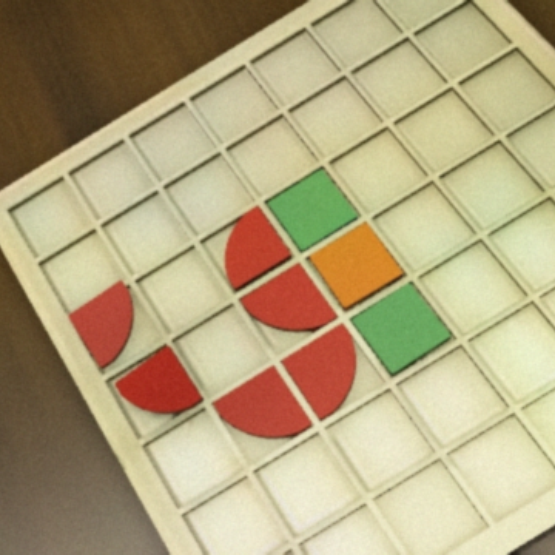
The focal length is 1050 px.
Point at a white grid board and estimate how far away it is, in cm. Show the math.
Location: (487, 145)
Edges: (238, 44), (518, 548)
Size in the image = √((518 - 238)² + (548 - 44)²) = 577 px
Actual size ≈ 21.9 cm
Distance = focal length · actual size / size in the image = 1050 · 21.9 / 577 = 39.9 cm
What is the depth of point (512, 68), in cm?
40.1
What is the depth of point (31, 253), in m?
0.417
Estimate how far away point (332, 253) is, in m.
0.386
